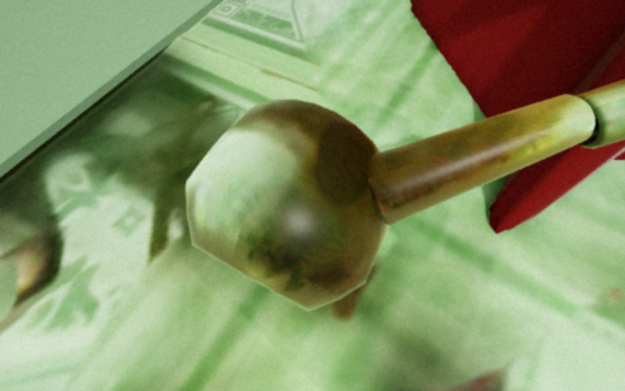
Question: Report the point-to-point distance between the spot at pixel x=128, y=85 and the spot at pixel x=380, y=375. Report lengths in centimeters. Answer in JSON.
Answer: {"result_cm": 28.4}

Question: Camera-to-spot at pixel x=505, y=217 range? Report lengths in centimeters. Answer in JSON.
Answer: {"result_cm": 12.4}

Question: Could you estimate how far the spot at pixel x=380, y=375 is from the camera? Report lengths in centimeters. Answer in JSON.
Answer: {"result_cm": 11.3}

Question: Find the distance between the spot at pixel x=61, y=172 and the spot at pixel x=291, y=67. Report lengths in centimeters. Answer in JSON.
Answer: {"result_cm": 19.4}

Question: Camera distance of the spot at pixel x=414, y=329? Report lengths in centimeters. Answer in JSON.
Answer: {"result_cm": 11.8}

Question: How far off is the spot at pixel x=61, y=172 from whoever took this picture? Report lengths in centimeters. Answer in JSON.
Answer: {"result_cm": 18.0}

